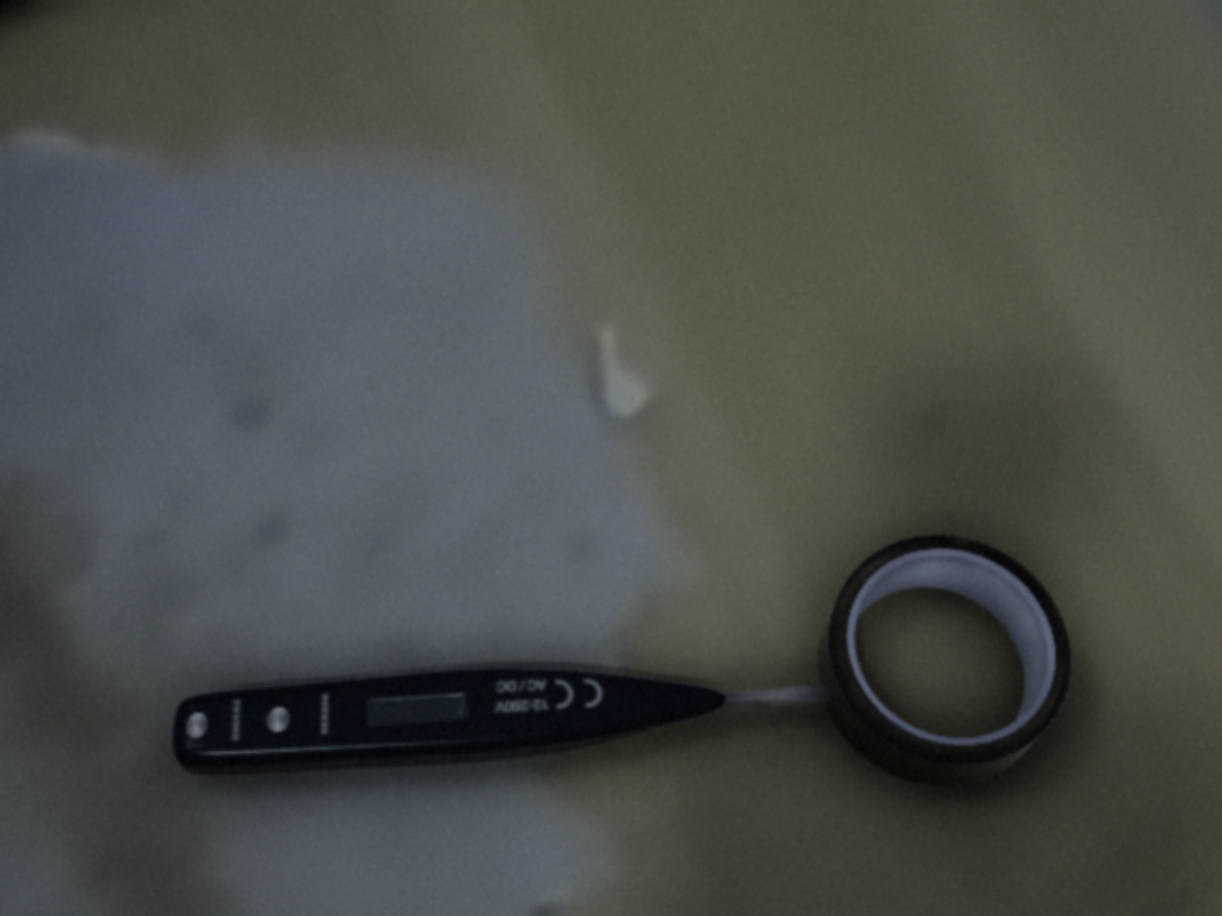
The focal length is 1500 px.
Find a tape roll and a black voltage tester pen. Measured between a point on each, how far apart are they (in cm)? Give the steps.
Tape roll: at (876, 738), depth ≈ 30.0 cm
Black voltage tester pen: at (252, 742), depth ≈ 28.1 cm
Offset in the image plane ≈ 11.8 cm
Depth offset = 30.0 - 28.1 = 1.9 cm
Total distance = √(offset in the image plane² + depth offset²) = √(11.8² + 1.9²) = 12.0 cm
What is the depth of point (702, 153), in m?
0.374
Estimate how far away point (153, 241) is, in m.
0.339
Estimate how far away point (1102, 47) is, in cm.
41.2
